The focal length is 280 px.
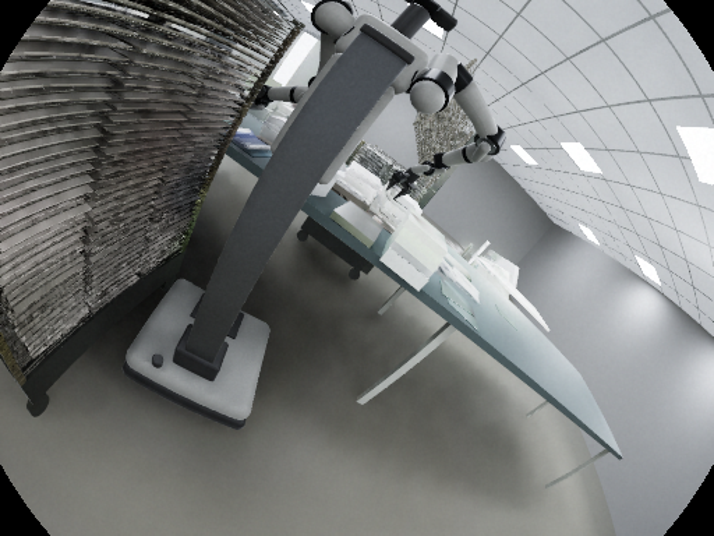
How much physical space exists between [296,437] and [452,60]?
141.7 centimetres

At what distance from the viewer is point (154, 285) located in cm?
94.8

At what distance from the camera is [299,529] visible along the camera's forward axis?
686 millimetres

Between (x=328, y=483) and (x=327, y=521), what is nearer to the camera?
(x=327, y=521)

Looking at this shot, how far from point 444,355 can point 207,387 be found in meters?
2.103

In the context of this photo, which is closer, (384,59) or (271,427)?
(384,59)

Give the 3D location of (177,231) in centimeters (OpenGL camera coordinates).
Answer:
(-68.5, 14.1, -91.5)

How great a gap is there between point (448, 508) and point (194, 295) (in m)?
1.664

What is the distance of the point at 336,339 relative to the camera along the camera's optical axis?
1684 millimetres

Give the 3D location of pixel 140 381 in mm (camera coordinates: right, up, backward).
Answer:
(-732, -383, -693)

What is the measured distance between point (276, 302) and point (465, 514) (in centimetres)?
170.3

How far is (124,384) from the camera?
2.308ft

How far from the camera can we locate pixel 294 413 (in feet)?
3.642

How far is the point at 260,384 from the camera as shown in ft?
3.670

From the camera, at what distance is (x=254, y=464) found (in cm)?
81.7

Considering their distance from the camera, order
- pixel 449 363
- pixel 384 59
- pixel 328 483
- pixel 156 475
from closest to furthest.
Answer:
pixel 384 59
pixel 156 475
pixel 328 483
pixel 449 363

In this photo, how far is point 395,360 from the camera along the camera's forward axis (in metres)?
1.883
